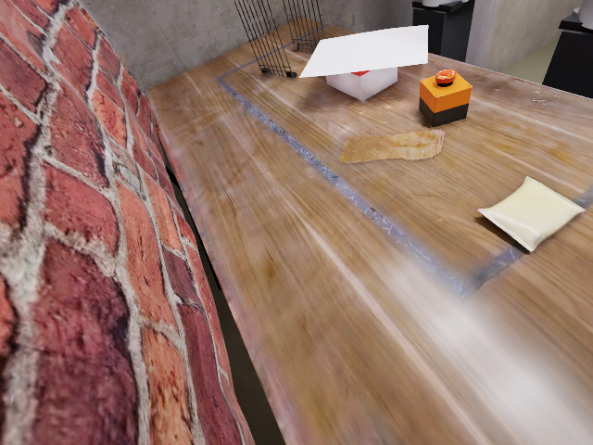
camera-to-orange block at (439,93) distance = 50.7 centimeters
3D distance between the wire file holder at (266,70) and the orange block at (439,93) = 60.8 centimeters
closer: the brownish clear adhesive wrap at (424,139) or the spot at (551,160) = the spot at (551,160)
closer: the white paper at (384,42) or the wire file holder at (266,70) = the white paper
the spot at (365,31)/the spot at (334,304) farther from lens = the spot at (365,31)
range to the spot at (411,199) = 45.5 centimeters
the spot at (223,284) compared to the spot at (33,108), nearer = the spot at (33,108)
